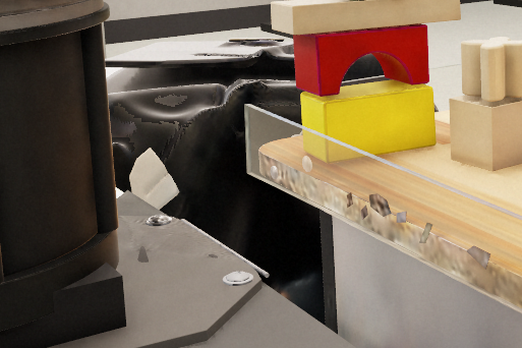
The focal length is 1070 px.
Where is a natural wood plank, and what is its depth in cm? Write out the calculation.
Position in the image: (420, 10)
Edge pixels: (271, 19), (459, 4)
Apparent span = √((459 − 271)² + (19 − 4)²) = 189 px
Actual span ≈ 9.3 cm
Distance from the camera = focal length × actual span ÷ apparent span = 1070 × 9.3 ÷ 189 = 52.7 cm
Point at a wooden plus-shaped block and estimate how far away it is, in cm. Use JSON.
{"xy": [493, 67], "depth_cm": 47.8}
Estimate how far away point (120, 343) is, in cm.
27.0
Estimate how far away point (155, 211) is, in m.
0.386
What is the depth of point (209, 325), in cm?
27.9
